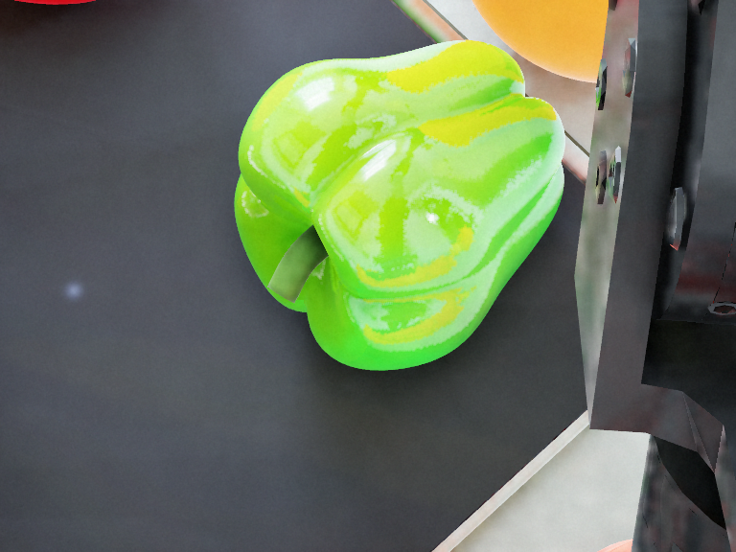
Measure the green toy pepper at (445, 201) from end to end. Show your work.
True span ≈ 7.7 cm
Edge pixels: (239, 232), (563, 184)
Span in the image = √((563 − 239)² + (232 − 184)²) = 328 px
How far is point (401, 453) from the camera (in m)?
0.457
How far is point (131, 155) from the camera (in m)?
0.484
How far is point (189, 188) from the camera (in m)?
0.481
